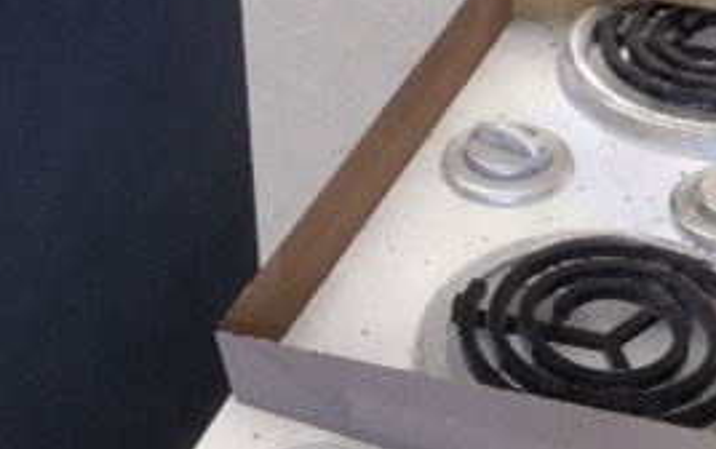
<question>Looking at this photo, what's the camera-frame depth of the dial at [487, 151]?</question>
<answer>62.5 centimeters.</answer>
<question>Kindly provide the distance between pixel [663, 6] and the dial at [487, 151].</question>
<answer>14.0 centimeters.</answer>
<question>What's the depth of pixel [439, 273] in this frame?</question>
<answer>58.2 centimeters.</answer>
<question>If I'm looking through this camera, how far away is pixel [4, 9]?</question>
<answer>60.6 centimeters.</answer>
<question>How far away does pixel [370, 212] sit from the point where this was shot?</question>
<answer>60.9 centimeters.</answer>
